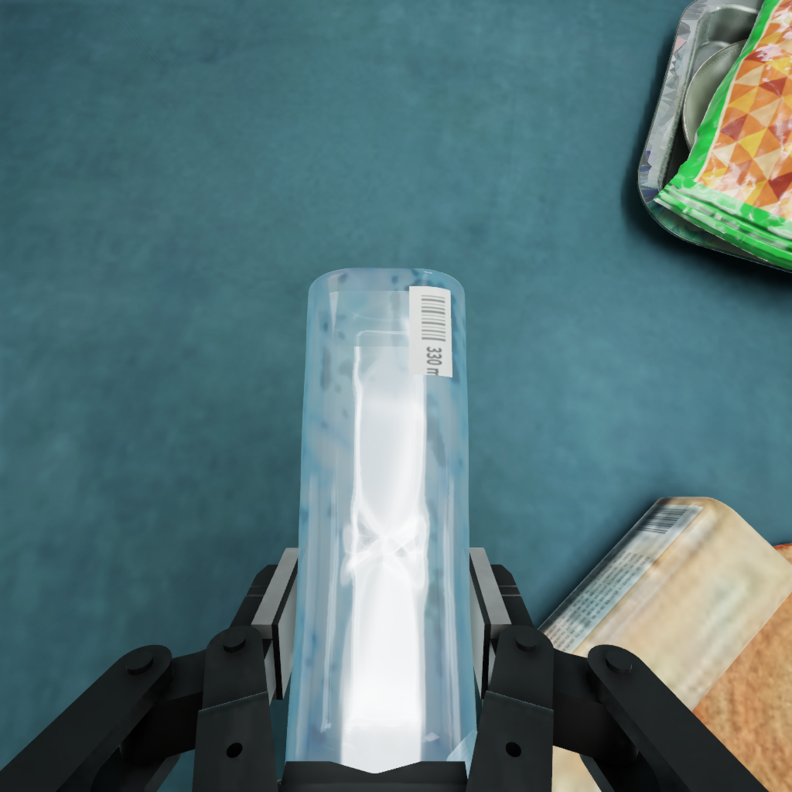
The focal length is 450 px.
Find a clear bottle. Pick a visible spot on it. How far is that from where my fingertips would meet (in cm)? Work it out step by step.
Where the fingertips would meet: at (384, 580), depth ~ 14.3 cm
Clear bottle: at (369, 635), depth ~ 11.1 cm
Forward = object depth - fingertip depth = 11.1 - 14.3 = -3.2 cm
Right of the fingertips ~ -0.3 cm
Down from the fingertips ~ 0.0 cm
Distance = sqrt(forward**2 + right**2 + down**2) = sqrt((-3.2)**2 + (-0.3)**2 + 0.0**2) = 3.2 cm
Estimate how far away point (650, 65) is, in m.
0.292
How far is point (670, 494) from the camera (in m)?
0.232
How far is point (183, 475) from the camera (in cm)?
23.4
